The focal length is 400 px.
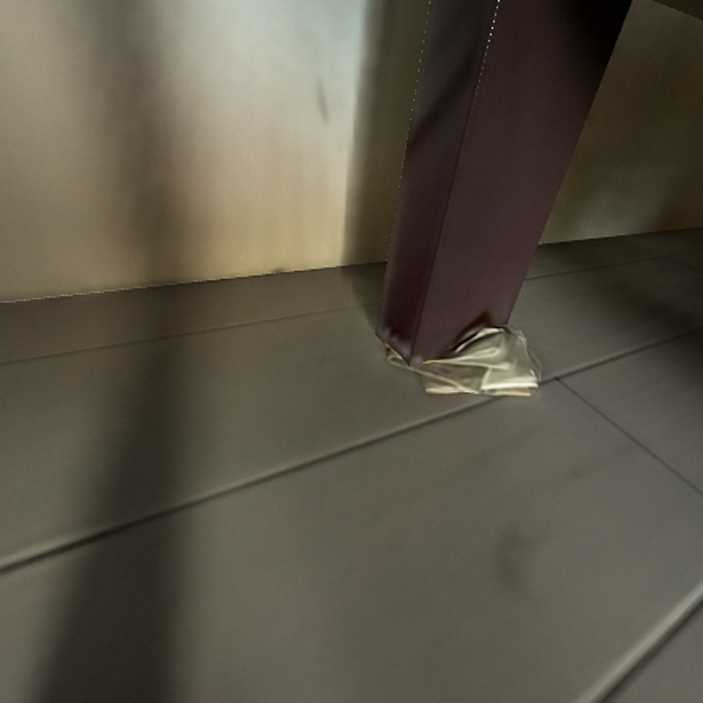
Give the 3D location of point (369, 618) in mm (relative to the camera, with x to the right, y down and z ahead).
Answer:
(9, 119, 180)

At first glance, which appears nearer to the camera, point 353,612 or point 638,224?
point 353,612

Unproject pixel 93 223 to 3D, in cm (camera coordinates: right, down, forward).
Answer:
(-21.0, -10.6, 33.6)

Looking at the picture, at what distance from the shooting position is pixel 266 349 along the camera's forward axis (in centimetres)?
32.6

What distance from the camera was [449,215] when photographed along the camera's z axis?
24.7cm

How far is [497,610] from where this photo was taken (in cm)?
18.6

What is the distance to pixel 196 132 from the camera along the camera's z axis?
0.327 m

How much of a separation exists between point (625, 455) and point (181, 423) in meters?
0.301

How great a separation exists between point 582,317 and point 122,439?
44.1 cm

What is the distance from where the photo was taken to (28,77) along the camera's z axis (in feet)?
0.887

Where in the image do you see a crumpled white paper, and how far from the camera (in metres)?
(510,372), 0.318 metres

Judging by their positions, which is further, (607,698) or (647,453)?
(647,453)

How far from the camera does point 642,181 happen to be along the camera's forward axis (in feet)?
2.075

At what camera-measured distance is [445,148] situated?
0.234 m

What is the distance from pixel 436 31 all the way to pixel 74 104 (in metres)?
0.253

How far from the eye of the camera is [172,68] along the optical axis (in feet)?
0.975

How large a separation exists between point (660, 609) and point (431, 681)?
124 mm

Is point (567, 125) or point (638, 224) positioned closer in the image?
point (567, 125)
